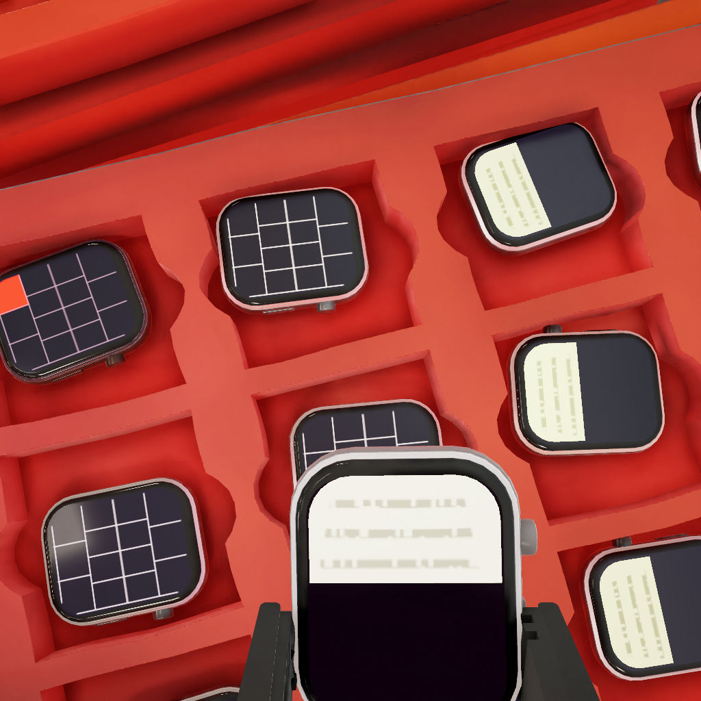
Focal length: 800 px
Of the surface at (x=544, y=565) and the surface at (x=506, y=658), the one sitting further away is the surface at (x=544, y=565).
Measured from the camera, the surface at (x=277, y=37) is 28.6 centimetres away.
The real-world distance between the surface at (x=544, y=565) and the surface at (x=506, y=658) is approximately 11.9 centimetres.
